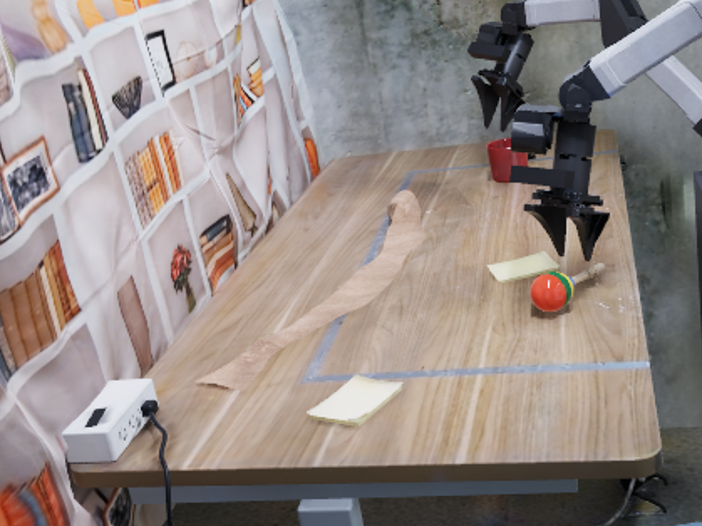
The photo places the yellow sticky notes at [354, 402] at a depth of 1.23 m.
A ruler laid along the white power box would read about 0.15 m.
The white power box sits 1.24 m from the camera.
